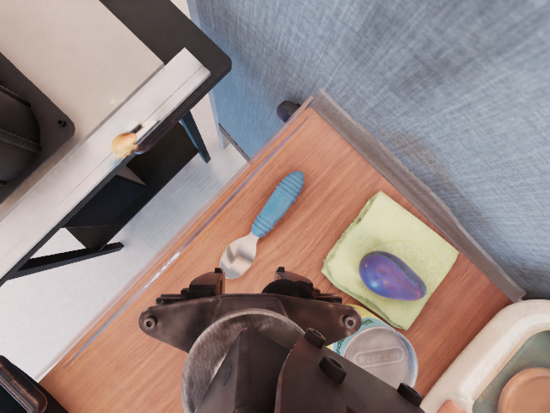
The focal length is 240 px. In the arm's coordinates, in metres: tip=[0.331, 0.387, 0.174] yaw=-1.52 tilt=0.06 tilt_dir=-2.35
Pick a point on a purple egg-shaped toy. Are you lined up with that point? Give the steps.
Purple egg-shaped toy: at (371, 268)
Where the gripper would land: (245, 266)
Error right in the image ≈ 0.113 m
Error up in the image ≈ 0.006 m
Image right, in the arm's axes = (cos(yaw), sin(yaw)) = (cos(-1.52), sin(-1.52)) = (0.051, -0.999)
Image up, in the arm's axes = (-sin(yaw), cos(yaw)) = (0.999, 0.051)
Move = error right × image right + error up × image up = 0.113 × (0.051, -0.999) + 0.006 × (0.999, 0.051) = (0.012, -0.113) m
Target = tip + move = (0.331, 0.387) + (0.012, -0.113) = (0.343, 0.274) m
Length of the move = √(0.012² + (-0.113)²) = 0.114 m
Lined up (within 0.02 m)? 0.114 ≥ 0.02, so no
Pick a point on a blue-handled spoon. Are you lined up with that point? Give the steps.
Blue-handled spoon: at (285, 194)
Where the gripper would land: (245, 266)
Error right in the image ≈ 0.040 m
Error up in the image ≈ 0.075 m
Image right, in the arm's axes = (cos(yaw), sin(yaw)) = (cos(-1.52), sin(-1.52)) = (0.051, -0.999)
Image up, in the arm's axes = (-sin(yaw), cos(yaw)) = (0.999, 0.051)
Move = error right × image right + error up × image up = 0.040 × (0.051, -0.999) + 0.075 × (0.999, 0.051) = (0.077, -0.036) m
Target = tip + move = (0.331, 0.387) + (0.077, -0.036) = (0.408, 0.351) m
Length of the move = √(0.077² + (-0.036)²) = 0.085 m
Lined up (within 0.02 m)? 0.085 ≥ 0.02, so no
